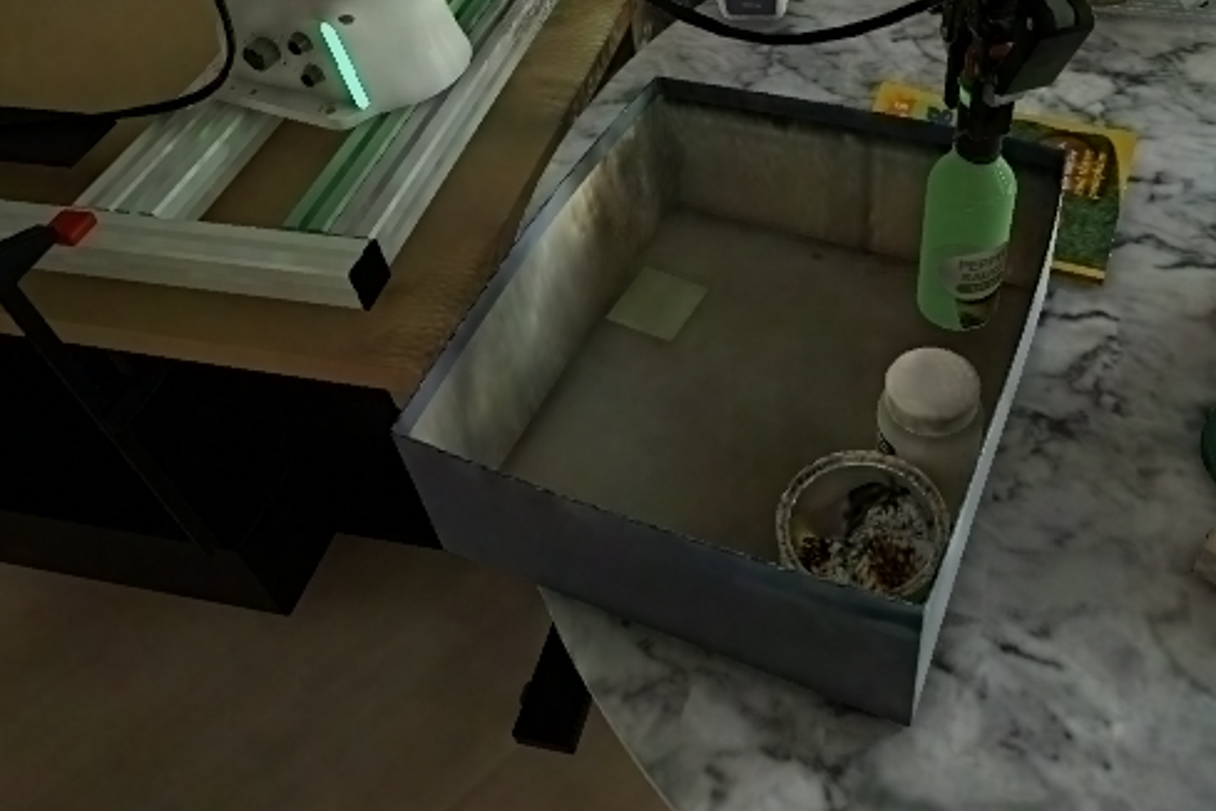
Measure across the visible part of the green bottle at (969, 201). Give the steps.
Actual span ≈ 4.8 cm
Edge pixels: (925, 195), (1013, 208)
Span in pixels = √((1013 − 925)² + (208 − 195)²) = 89 px
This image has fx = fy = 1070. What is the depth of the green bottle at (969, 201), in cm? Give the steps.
Depth = focal length × actual span ÷ span in pixels = 1070 × 4.8 ÷ 89 = 57.7 cm
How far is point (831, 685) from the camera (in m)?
0.509
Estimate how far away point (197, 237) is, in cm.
79.0
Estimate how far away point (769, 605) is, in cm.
47.3
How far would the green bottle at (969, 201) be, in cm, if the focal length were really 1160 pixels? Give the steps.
Depth = focal length × actual span ÷ span in pixels = 1160 × 4.8 ÷ 89 = 62.6 cm
